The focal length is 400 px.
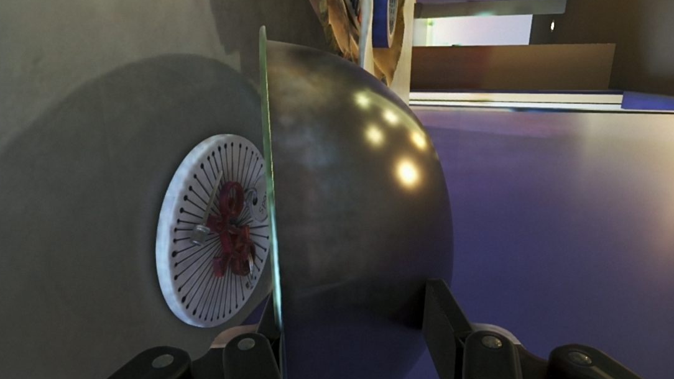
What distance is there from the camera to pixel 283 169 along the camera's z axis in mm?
117

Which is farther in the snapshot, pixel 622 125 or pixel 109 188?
pixel 622 125

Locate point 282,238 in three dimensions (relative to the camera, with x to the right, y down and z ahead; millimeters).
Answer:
(-15, 14, 113)

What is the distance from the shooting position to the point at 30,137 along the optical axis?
0.119m

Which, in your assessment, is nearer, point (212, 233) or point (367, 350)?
point (367, 350)

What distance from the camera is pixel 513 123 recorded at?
129.5 centimetres

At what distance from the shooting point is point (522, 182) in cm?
63.0

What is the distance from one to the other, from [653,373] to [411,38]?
833 mm

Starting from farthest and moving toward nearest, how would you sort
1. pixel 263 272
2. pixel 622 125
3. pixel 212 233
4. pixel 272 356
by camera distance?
1. pixel 622 125
2. pixel 263 272
3. pixel 212 233
4. pixel 272 356

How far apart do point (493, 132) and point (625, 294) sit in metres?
0.884

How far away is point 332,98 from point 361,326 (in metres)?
0.075

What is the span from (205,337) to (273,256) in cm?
13.8

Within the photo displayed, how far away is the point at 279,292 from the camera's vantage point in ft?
0.350

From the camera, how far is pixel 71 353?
13.9 cm

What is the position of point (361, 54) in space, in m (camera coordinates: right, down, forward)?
(0.017, -0.095, 0.278)

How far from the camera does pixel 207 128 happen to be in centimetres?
20.2

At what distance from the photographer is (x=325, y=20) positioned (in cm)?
21.8
